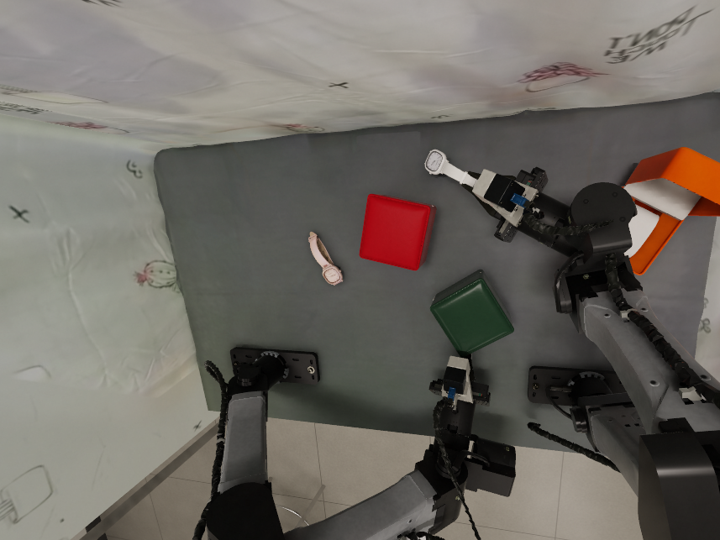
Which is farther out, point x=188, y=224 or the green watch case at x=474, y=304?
point x=188, y=224
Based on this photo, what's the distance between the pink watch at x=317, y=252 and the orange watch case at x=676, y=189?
approximately 0.566 m
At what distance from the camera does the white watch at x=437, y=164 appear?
approximately 0.479 m
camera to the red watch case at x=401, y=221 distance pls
approximately 0.493 m
